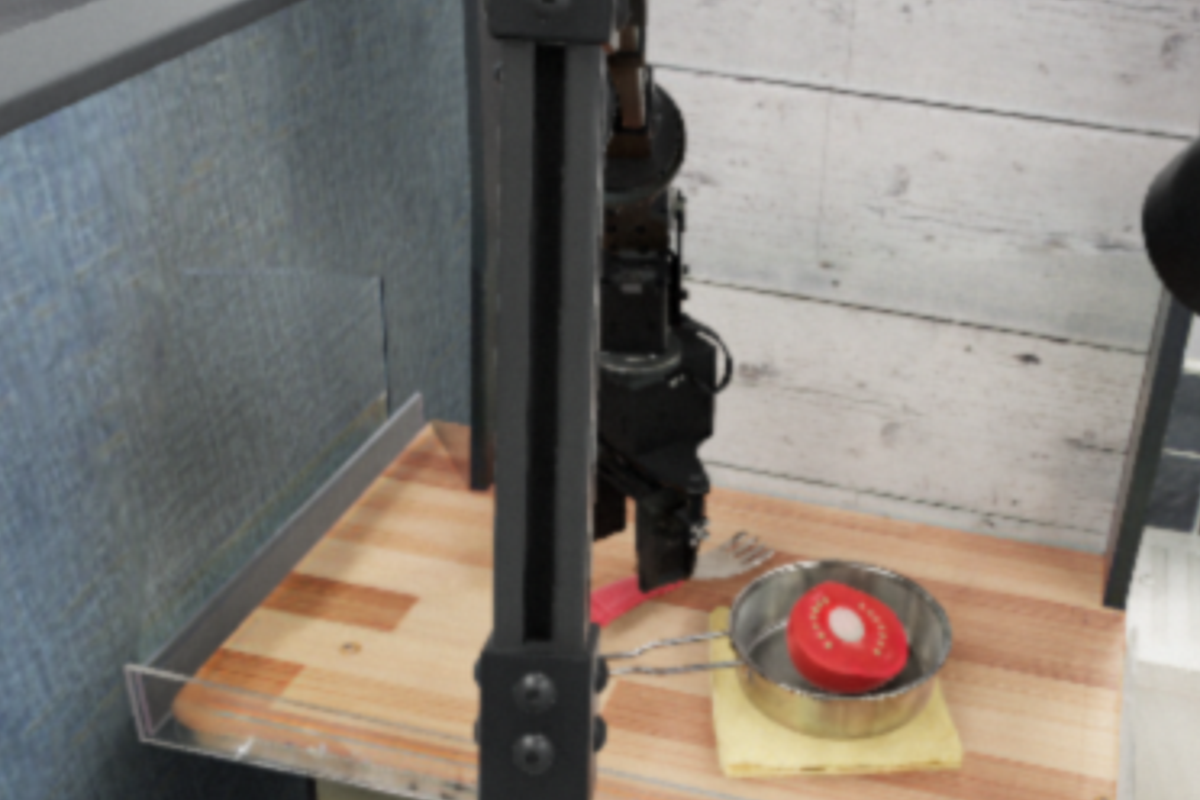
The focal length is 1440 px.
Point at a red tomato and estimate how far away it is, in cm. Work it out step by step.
Pixel: (824, 627)
Edge pixels: (846, 587), (846, 692)
Span in the image = 692 − 587 = 105 px
Physical span ≈ 4.9 cm
Depth = focal length × physical span ÷ span in the image = 1440 × 4.9 ÷ 105 = 67.2 cm
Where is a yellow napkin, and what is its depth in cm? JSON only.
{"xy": [933, 727], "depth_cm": 63.1}
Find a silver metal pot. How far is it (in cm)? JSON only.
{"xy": [888, 708], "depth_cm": 61.1}
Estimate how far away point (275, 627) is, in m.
0.67
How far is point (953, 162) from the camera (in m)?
0.67
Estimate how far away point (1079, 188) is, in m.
0.67
